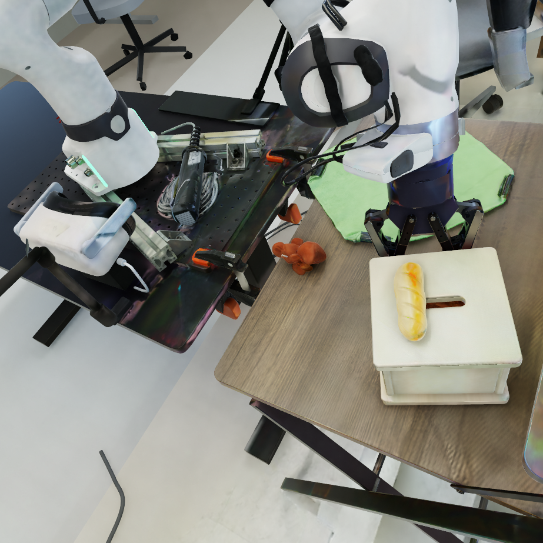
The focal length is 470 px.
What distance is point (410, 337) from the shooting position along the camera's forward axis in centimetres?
49.8

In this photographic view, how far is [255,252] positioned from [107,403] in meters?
0.931

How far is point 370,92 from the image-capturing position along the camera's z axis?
1.482 ft

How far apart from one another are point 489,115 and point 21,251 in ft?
5.868

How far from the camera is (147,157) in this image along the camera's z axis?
0.918m

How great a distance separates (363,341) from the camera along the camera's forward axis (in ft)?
2.125

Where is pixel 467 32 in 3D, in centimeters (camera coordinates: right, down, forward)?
(56.4, -68.9, 133.2)

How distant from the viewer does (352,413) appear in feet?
1.942

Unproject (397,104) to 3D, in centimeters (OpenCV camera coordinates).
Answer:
(11.2, -14.8, 41.1)

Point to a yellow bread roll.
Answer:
(412, 293)

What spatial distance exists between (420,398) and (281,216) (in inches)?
23.30

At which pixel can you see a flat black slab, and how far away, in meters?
[192,103], 1.143 meters

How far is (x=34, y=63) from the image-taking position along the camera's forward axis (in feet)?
2.339

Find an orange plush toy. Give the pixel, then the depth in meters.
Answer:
[287, 252], 0.741 meters

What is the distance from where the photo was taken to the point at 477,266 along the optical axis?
54.1 centimetres

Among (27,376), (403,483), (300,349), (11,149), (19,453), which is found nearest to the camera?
(300,349)

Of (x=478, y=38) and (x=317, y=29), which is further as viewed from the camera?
(x=478, y=38)

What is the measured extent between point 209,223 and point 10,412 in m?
1.292

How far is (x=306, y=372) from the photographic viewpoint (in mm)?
643

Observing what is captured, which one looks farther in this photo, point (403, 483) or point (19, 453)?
point (19, 453)
